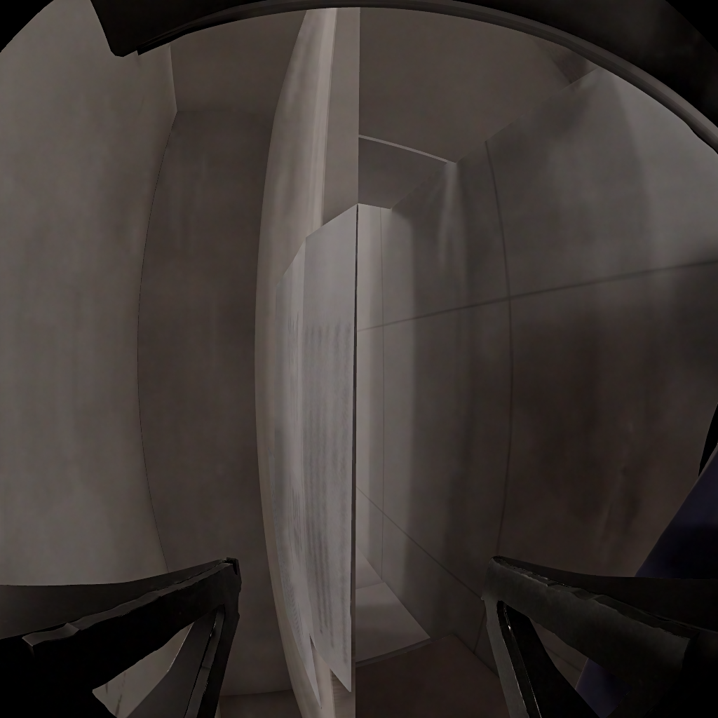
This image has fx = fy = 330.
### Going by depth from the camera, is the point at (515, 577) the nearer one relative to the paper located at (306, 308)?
Yes

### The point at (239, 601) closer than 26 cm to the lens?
No

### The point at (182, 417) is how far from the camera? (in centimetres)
50 cm

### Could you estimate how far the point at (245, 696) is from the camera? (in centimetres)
50 cm

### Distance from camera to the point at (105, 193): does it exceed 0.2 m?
Yes

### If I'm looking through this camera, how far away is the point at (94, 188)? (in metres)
0.24 m

